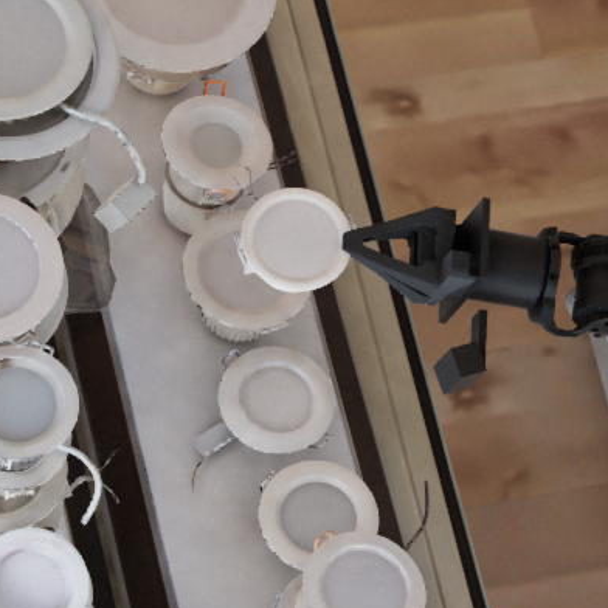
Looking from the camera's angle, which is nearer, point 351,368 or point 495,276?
point 495,276

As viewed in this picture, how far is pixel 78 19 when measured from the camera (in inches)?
81.51

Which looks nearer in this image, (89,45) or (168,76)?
(89,45)

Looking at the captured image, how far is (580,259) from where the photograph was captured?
2.13 metres

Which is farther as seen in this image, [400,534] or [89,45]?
[400,534]

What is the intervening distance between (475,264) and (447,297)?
0.08 meters

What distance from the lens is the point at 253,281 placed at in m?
2.22

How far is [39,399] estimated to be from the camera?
6.432 feet

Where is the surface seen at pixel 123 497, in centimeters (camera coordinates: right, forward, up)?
(-14.6, 222.3, -15.6)

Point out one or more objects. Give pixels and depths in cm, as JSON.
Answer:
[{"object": "white small ring downlight", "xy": [200, 180], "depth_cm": 221.2}]

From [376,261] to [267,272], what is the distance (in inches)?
3.29

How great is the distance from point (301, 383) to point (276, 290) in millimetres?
79

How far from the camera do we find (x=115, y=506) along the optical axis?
2.23m

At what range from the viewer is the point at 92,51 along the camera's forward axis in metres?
2.06

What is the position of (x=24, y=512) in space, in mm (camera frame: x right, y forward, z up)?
(-207, 2030, -154)

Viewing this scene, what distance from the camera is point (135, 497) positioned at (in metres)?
2.22

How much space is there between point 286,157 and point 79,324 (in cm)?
22.2

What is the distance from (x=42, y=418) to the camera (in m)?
1.96
